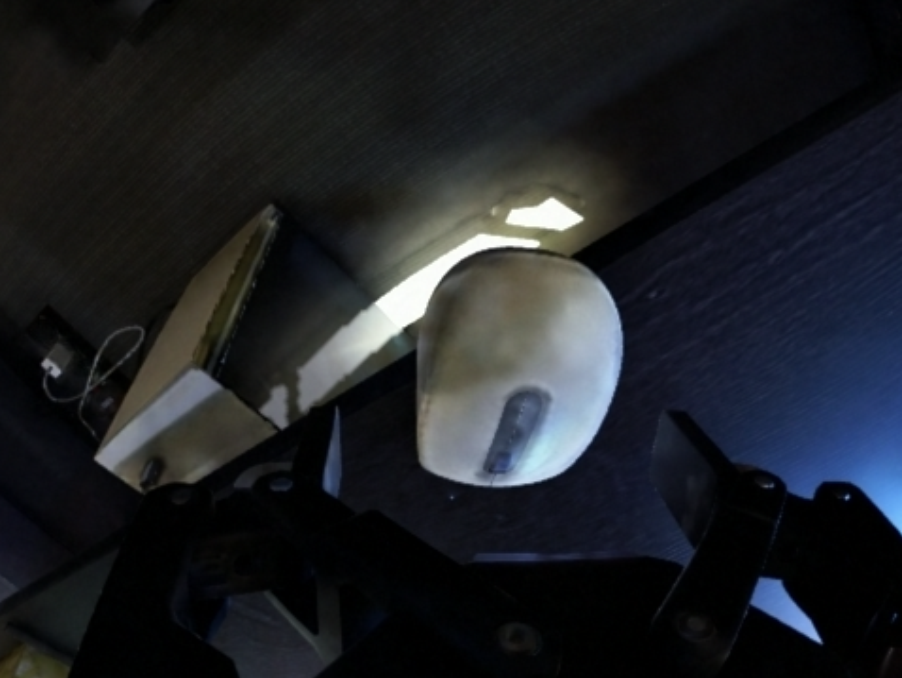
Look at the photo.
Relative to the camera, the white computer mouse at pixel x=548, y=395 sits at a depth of 0.17 metres.
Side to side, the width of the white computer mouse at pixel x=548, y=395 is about 0.06 metres.
